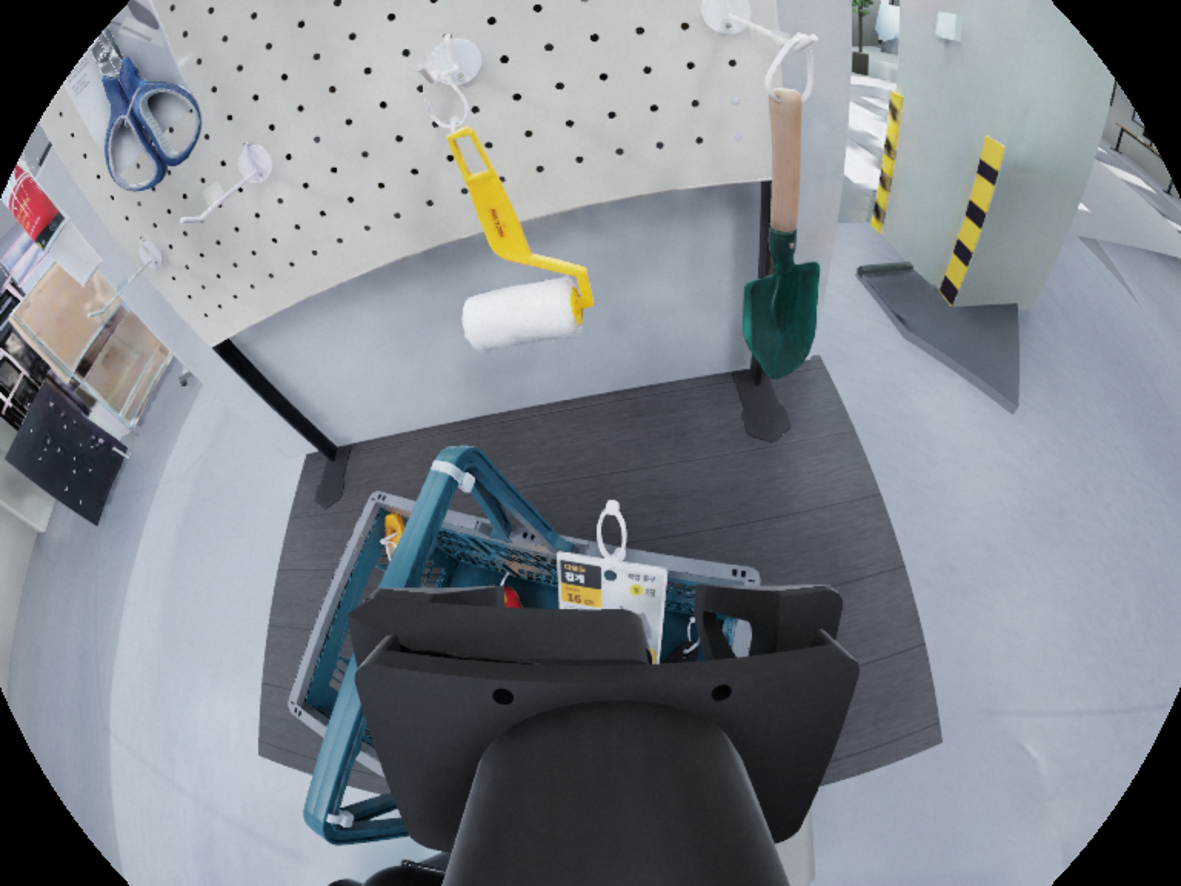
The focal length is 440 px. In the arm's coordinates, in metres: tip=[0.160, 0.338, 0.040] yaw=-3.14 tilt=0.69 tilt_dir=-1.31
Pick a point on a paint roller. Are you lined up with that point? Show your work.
Paint roller: pixel (528, 322)
Going straight down, the gripper lands at: (633, 638)
Gap right in the picture ~ -0.046 m
Gap up in the picture ~ 0.176 m
Picture right, in the arm's axes = (cos(yaw), sin(yaw)) = (cos(-3.14), sin(-3.14)) = (-1.000, -0.002)
Picture up, in the arm's axes = (-sin(yaw), cos(yaw)) = (0.002, -1.000)
Move = gap right * picture right + gap up * picture up = -0.046 * (-1.000, -0.002) + 0.176 * (0.002, -1.000) = (0.046, -0.176) m
Target = tip + move = (0.160, 0.338) + (0.046, -0.176) = (0.206, 0.162) m
Distance to move = sqrt(0.046**2 + (-0.176)**2) = 0.182 m
Lined up (within 0.02 m)? 0.182 >= 0.02, so no
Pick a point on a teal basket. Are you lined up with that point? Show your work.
Teal basket: pixel (451, 546)
Going straight down, the gripper lands at: (633, 638)
Gap right in the picture ~ -0.169 m
Gap up in the picture ~ 0.089 m
Picture right, in the arm's axes = (cos(yaw), sin(yaw)) = (cos(-3.14), sin(-3.14)) = (-1.000, -0.002)
Picture up, in the arm's axes = (-sin(yaw), cos(yaw)) = (0.002, -1.000)
Move = gap right * picture right + gap up * picture up = -0.169 * (-1.000, -0.002) + 0.089 * (0.002, -1.000) = (0.169, -0.089) m
Target = tip + move = (0.160, 0.338) + (0.169, -0.089) = (0.329, 0.249) m
Distance to move = sqrt(0.169**2 + (-0.089)**2) = 0.191 m
Lined up (within 0.02 m)? 0.191 >= 0.02, so no
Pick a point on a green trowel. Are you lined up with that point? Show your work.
Green trowel: pixel (778, 323)
Going straight down, the gripper lands at: (633, 638)
Gap right in the picture ~ 0.123 m
Gap up in the picture ~ 0.186 m
Picture right, in the arm's axes = (cos(yaw), sin(yaw)) = (cos(-3.14), sin(-3.14)) = (-1.000, -0.002)
Picture up, in the arm's axes = (-sin(yaw), cos(yaw)) = (0.002, -1.000)
Move = gap right * picture right + gap up * picture up = 0.123 * (-1.000, -0.002) + 0.186 * (0.002, -1.000) = (-0.123, -0.186) m
Target = tip + move = (0.160, 0.338) + (-0.123, -0.186) = (0.037, 0.152) m
Distance to move = sqrt((-0.123)**2 + (-0.186)**2) = 0.223 m
Lined up (within 0.02 m)? 0.223 >= 0.02, so no
